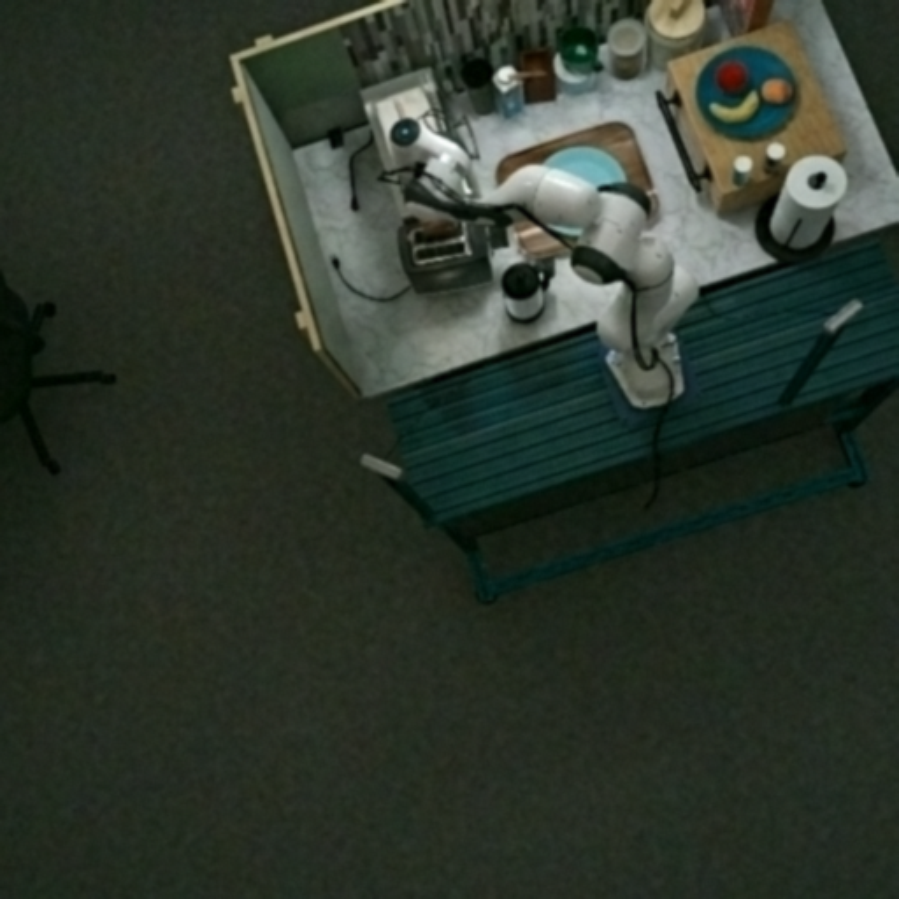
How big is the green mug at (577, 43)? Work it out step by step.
True size ≈ 13.0 cm
Edge pixels: (574, 26), (584, 75)
Apparent size = √((584 - 574)² + (75 - 26)²) = 50 px
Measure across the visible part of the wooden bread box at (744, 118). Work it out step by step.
True size ≈ 38.1 cm
Edge pixels: (676, 146), (819, 89)
Apparent size = √((819 - 676)² + (146 - 89)²) = 154 px
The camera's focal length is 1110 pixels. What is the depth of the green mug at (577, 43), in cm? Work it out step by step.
Distance = focal length × true size / apparent size = 1110 × 13.0 / 50 = 288.6 cm
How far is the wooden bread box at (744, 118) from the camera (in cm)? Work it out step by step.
Distance = focal length × true size / apparent size = 1110 × 38.1 / 154 = 274.6 cm
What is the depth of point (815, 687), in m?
3.483
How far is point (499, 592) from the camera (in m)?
3.558
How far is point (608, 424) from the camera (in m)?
2.879
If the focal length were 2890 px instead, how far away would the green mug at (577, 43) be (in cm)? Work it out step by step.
Distance = focal length × true size / apparent size = 2890 × 13.0 / 50 = 751.4 cm
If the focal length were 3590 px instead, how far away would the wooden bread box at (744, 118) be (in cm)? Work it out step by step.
Distance = focal length × true size / apparent size = 3590 × 38.1 / 154 = 888.2 cm
